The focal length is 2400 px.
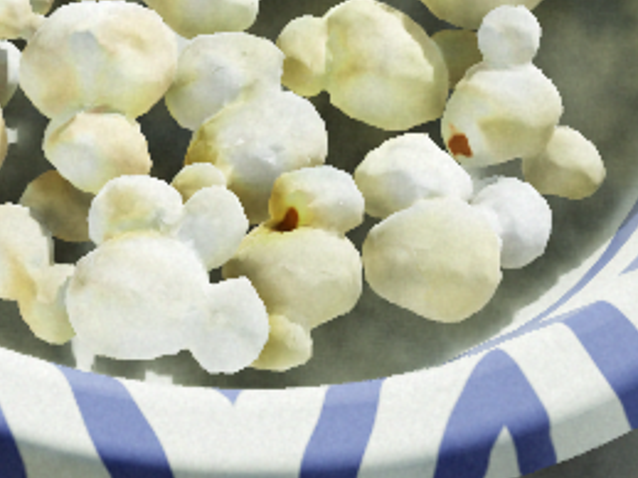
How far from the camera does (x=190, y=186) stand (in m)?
0.250

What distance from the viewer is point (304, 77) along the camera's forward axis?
0.864ft

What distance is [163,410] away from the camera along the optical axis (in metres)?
0.214

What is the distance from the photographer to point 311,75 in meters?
0.263

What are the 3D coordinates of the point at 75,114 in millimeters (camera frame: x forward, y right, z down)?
(253, -26, -13)

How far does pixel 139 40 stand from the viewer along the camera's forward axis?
253 millimetres

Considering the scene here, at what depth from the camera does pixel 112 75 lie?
252 millimetres

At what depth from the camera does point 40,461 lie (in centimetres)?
21.2

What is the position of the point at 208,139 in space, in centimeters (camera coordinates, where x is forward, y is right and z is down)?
(25.7, -1.2, -1.1)

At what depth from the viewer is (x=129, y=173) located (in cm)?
25.2

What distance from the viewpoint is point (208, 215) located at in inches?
9.56
